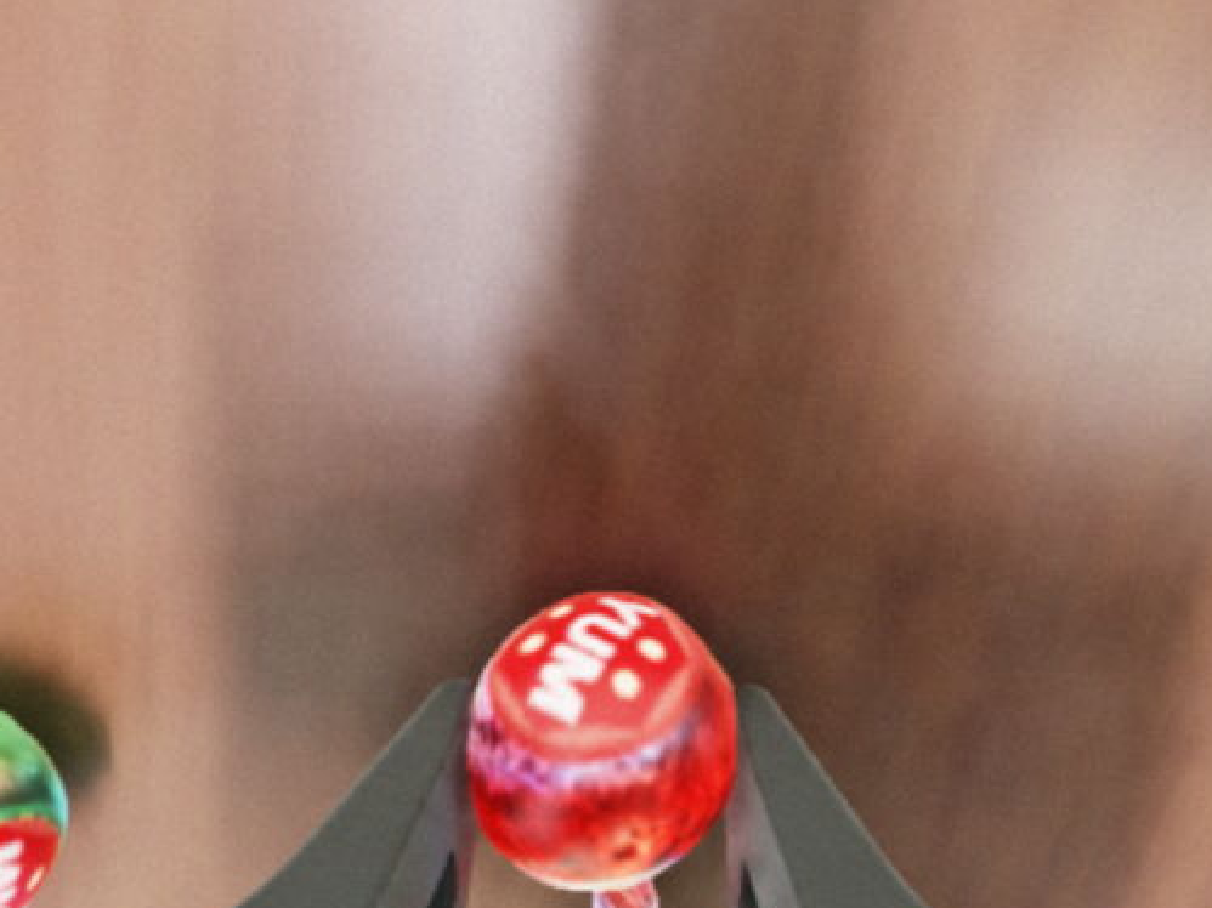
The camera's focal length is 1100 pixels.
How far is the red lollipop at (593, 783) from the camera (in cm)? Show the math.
True span: about 2.3 cm
Opposite edges: (468, 738), (711, 827)
Span in pixels = sqrt((711 - 468)^2 + (827 - 738)^2) = 259 px
Distance = focal length * true span / span in pixels = 1100 * 2.3 / 259 = 9.8 cm
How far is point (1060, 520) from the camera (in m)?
0.11
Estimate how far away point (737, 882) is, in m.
0.10
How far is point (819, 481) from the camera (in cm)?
11.1
